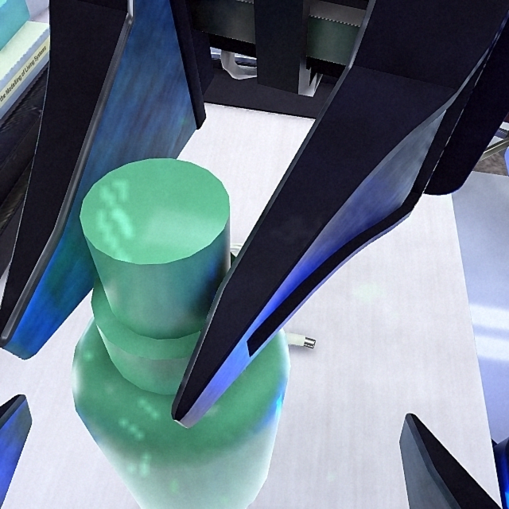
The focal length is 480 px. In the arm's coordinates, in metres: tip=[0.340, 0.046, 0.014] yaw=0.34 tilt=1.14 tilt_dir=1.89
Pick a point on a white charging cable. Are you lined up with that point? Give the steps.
White charging cable: pixel (300, 340)
Where the gripper would land, going straight down: (216, 476)
Gap right in the image ≈ 0.042 m
Gap up in the image ≈ 0.106 m
Image right, in the arm's axes = (cos(yaw), sin(yaw)) = (cos(0.34), sin(0.34)) = (0.943, 0.333)
Image up, in the arm's axes = (-sin(yaw), cos(yaw)) = (-0.333, 0.943)
Move = gap right * image right + gap up * image up = 0.042 * (0.943, 0.333) + 0.106 * (-0.333, 0.943) = (0.004, 0.114) m
Target = tip + move = (0.340, 0.046) + (0.004, 0.114) = (0.344, 0.160) m
Distance to move = sqrt(0.004^2 + 0.114^2) = 0.114 m
Lined up (within 0.02 m)? 0.114 >= 0.02, so no
